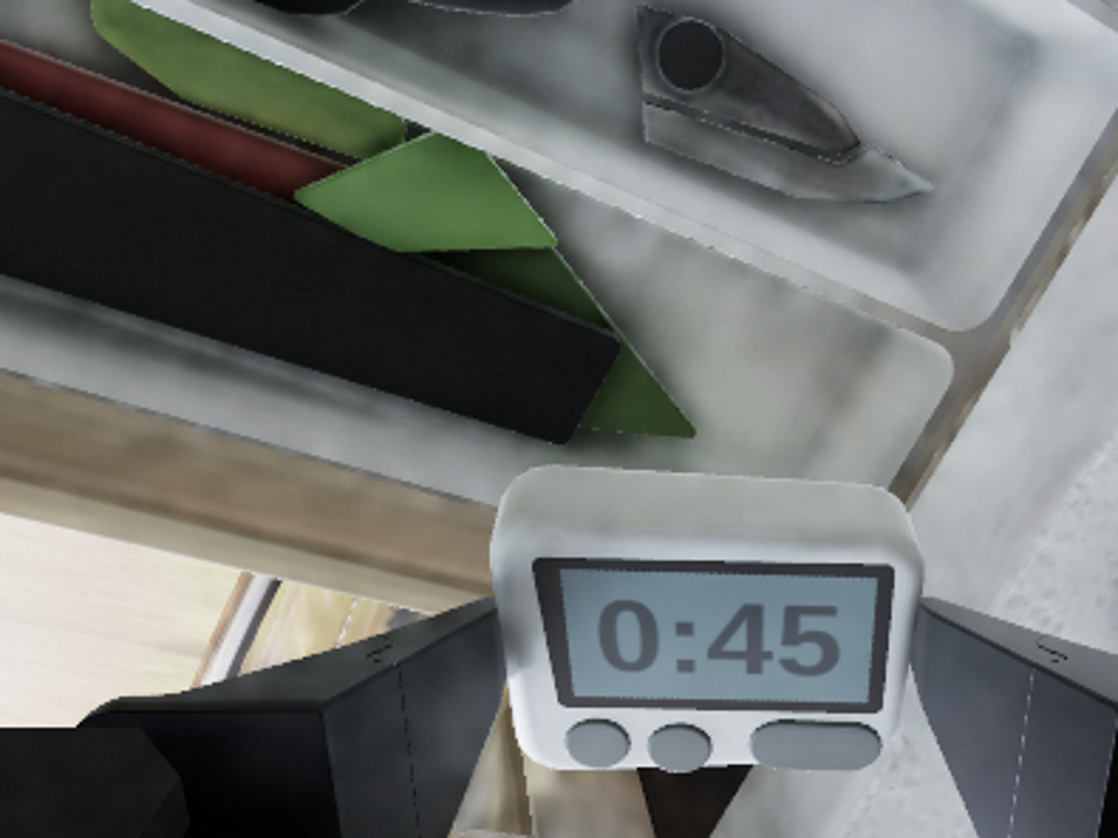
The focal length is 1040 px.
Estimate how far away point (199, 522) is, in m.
0.23
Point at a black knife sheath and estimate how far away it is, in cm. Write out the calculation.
Position in the image: (145, 259)
Edges: (236, 348), (285, 201)
Apparent span = √((285 − 236)² + (348 − 201)²) = 155 px
Real span ≈ 4.3 cm
Distance from the camera = focal length × real span ÷ apparent span = 1040 × 4.3 ÷ 155 = 28.9 cm
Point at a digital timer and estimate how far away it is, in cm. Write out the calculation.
Position in the image: (635, 607)
Edges: (498, 615), (916, 626)
Apparent span = √((916 − 498)² + (626 − 615)²) = 418 px
Real span ≈ 7.0 cm
Distance from the camera = focal length × real span ÷ apparent span = 1040 × 7.0 ÷ 418 = 17.4 cm
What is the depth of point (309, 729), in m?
0.11
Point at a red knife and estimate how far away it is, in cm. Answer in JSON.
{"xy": [145, 117], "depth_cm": 25.8}
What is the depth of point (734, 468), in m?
0.36
